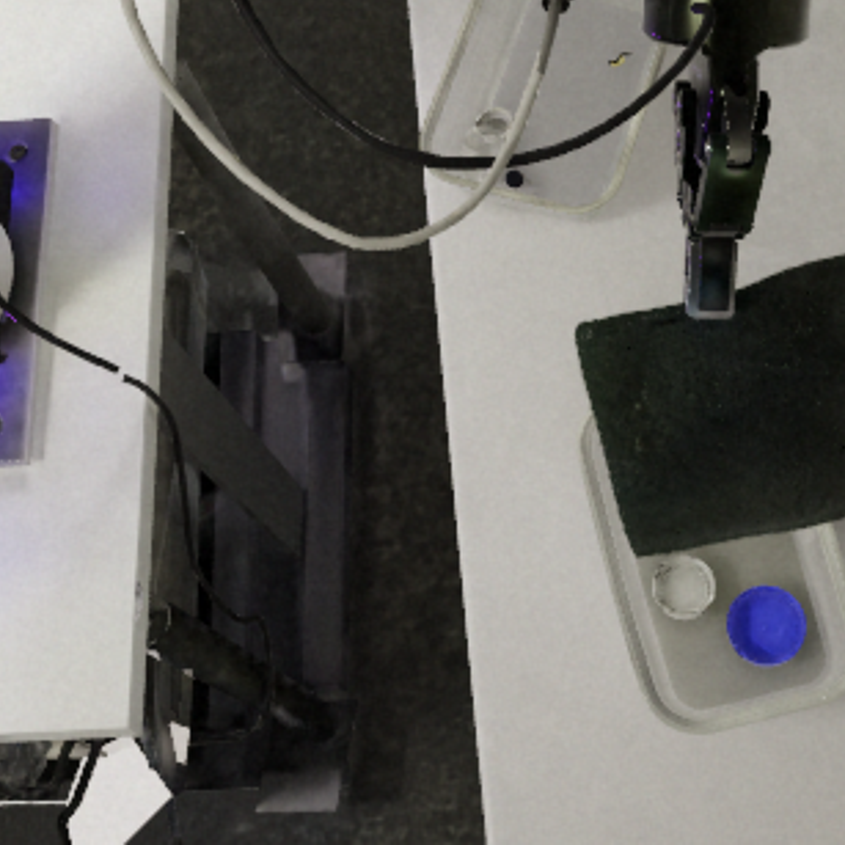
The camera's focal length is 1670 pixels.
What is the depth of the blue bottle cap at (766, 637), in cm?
83.5
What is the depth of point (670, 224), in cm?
94.3
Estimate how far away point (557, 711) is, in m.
0.857
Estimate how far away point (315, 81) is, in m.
2.039
